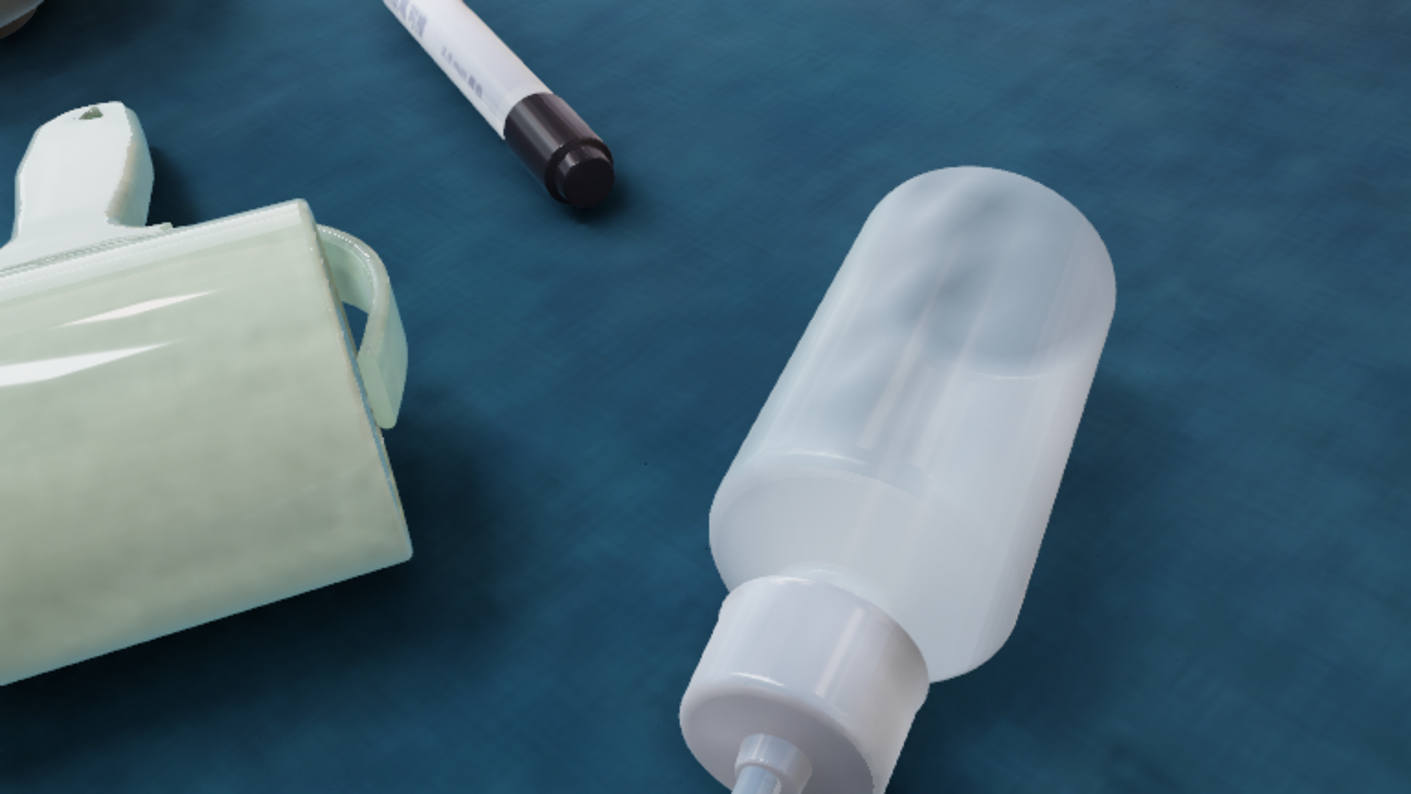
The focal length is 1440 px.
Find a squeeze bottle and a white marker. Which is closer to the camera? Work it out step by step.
Squeeze bottle: pixel (947, 416), depth: about 20.6 cm
White marker: pixel (489, 59), depth: about 36.4 cm
Depths: 20.6 < 36.4
Closer to the camera: squeeze bottle
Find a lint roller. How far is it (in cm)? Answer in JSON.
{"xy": [256, 403], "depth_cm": 21.3}
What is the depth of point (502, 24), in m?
0.418
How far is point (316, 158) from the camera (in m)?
0.369
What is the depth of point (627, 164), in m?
0.354
